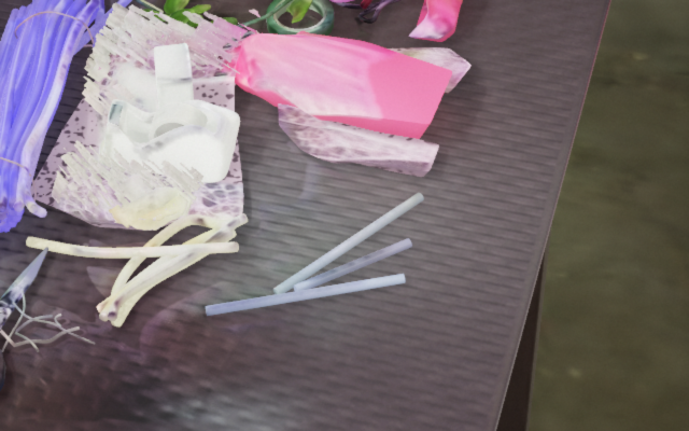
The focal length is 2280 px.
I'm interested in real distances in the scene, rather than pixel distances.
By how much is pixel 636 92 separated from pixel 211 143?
125.2 cm

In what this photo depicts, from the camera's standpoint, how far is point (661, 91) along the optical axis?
298.5 cm

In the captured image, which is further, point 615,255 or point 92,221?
point 615,255

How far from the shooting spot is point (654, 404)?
261.5 cm

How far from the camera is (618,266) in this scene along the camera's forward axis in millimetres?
2766

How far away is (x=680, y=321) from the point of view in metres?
2.704

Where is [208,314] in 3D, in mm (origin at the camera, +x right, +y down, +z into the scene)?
(-105, 76, 1753)

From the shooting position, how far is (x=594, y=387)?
2634 millimetres

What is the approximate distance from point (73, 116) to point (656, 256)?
1071 millimetres

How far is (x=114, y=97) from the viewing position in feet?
6.228

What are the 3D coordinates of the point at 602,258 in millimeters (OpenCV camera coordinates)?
(314, 52, 2776)

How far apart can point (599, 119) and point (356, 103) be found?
3.707ft

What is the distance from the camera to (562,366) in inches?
104.55

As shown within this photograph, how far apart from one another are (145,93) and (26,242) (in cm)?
19.1

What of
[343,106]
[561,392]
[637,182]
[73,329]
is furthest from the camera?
[637,182]

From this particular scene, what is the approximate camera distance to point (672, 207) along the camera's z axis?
2.836 m

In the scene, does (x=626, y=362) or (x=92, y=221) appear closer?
(x=92, y=221)
